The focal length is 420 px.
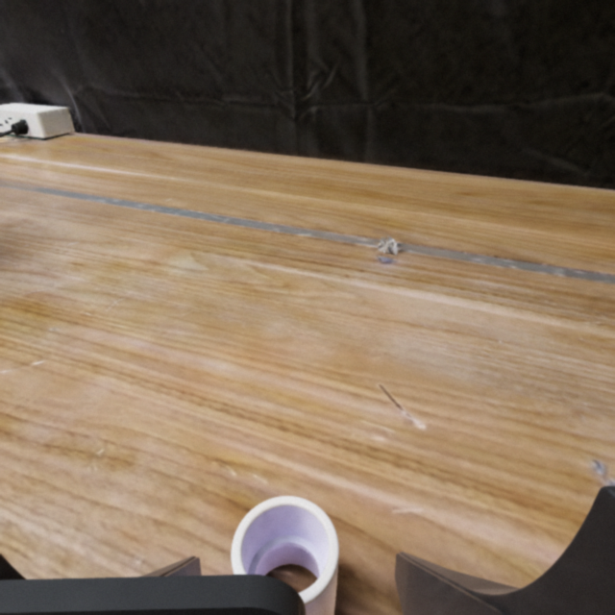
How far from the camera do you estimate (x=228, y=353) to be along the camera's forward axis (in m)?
0.27

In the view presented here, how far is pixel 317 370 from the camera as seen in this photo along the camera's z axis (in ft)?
0.85

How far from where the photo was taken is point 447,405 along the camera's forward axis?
234 mm

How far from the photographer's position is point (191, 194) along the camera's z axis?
0.52 metres

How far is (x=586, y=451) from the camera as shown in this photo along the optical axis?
8.24 inches

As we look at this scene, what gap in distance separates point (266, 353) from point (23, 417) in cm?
13.9

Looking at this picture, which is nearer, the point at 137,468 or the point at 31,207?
the point at 137,468

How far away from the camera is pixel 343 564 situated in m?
0.17

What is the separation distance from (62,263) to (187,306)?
0.472 feet

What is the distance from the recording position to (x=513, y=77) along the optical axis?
0.53 metres

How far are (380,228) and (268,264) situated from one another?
13.5 centimetres

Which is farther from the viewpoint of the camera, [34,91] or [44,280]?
[34,91]

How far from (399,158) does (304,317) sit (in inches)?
16.23

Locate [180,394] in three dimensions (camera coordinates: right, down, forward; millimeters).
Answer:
(-74, 50, 242)

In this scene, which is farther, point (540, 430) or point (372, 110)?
point (372, 110)

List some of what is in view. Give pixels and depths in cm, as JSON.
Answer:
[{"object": "white power strip box", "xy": [12, 118], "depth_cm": 75.6}, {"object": "white connector", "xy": [267, 535], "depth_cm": 14.9}]

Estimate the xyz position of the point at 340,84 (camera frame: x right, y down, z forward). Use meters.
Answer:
(0.047, -0.317, 0.592)

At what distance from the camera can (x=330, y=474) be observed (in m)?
0.20
